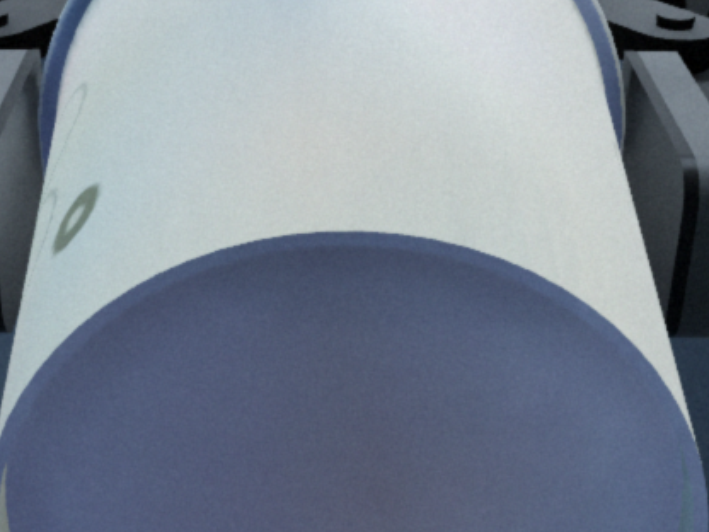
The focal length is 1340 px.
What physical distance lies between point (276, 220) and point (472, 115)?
2.4 centimetres

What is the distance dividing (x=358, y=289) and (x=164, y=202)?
0.01m

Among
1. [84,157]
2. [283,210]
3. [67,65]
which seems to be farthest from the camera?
[67,65]

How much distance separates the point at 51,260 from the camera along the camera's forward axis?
0.343 feet

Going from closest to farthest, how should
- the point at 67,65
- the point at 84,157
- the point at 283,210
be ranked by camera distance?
the point at 283,210
the point at 84,157
the point at 67,65

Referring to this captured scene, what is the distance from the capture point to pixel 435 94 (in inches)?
4.18

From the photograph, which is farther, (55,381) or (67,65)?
(67,65)

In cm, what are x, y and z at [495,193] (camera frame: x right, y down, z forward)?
(1.0, -0.5, 9.5)

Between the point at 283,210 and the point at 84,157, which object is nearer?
the point at 283,210

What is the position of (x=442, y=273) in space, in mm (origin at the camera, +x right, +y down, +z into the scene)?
(6, 1, 93)

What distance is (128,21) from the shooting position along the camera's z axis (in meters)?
0.14

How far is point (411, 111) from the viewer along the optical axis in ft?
0.34

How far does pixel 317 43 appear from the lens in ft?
0.37

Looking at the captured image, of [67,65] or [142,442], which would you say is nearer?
[142,442]

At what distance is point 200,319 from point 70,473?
1.7 centimetres

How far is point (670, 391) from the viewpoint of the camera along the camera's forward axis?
92 mm

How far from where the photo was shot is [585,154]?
4.52 inches

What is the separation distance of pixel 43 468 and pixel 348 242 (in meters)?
0.03

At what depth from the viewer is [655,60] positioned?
0.17 m

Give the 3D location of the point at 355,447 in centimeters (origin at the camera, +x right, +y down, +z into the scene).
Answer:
(0.0, 1.3, 9.9)

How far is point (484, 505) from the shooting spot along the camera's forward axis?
0.335ft

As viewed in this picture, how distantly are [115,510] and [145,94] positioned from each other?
36 mm

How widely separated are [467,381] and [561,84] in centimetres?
3.9
